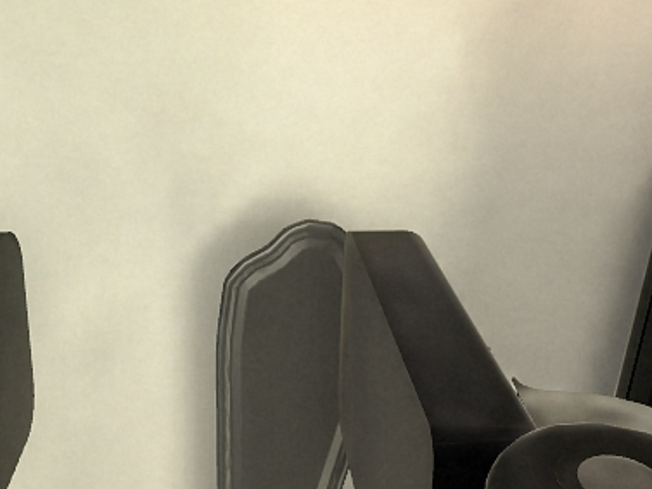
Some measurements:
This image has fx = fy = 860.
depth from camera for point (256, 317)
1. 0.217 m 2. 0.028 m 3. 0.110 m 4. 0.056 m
3

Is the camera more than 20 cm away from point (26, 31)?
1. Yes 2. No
2

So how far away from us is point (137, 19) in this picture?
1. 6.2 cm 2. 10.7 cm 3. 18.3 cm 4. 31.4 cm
2

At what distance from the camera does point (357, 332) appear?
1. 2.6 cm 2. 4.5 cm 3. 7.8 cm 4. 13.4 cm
3

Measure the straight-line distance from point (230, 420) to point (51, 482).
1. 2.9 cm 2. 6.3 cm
1

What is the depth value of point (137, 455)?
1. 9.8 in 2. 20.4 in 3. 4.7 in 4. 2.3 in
3

